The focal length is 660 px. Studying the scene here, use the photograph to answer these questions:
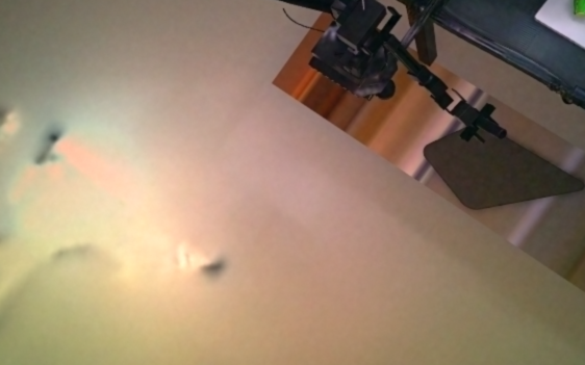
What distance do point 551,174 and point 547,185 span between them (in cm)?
4.2

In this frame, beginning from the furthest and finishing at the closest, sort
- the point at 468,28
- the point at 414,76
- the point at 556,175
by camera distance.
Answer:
1. the point at 556,175
2. the point at 468,28
3. the point at 414,76

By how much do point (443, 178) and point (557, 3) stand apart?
84.6 cm

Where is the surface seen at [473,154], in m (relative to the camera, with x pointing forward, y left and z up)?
(2.334, -0.636, 0.099)

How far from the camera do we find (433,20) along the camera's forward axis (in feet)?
5.607

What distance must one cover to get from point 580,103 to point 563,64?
104 millimetres

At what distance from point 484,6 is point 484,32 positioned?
6.9 centimetres

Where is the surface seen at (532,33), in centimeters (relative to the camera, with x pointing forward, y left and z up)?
(163.0, -58.8, 36.5)

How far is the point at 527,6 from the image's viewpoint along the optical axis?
1.645 meters

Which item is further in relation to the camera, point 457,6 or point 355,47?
point 457,6

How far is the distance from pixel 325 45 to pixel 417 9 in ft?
0.843

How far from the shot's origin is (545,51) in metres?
1.614

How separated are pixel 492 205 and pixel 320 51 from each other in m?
0.950

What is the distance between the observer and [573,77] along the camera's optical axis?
5.208 ft

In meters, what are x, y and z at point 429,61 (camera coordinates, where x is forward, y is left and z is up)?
(2.412, -0.498, 0.439)

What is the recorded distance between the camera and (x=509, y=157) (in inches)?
90.59

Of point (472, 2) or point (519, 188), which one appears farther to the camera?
point (519, 188)

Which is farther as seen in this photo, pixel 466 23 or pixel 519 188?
pixel 519 188

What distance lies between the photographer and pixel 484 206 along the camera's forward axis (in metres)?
2.294

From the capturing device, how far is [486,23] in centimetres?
166.3

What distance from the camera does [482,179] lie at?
2.311 m

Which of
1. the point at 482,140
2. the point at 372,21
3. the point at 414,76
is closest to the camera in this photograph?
the point at 372,21

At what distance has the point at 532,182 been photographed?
2.267 m
